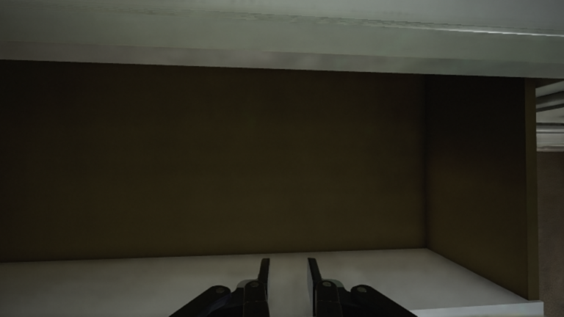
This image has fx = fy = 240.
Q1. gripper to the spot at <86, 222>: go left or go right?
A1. left

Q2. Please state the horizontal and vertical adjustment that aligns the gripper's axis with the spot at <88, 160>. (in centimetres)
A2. 23.3 cm to the left, 8.1 cm up

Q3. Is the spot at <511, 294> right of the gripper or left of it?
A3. right

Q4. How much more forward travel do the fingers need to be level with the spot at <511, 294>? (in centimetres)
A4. 2.4 cm

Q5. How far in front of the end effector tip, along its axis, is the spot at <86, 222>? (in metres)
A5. 0.100 m

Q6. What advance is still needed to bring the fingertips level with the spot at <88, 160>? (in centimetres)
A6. 10.3 cm

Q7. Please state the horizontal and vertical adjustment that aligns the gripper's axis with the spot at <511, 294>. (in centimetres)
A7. 19.3 cm to the right, 3.3 cm down

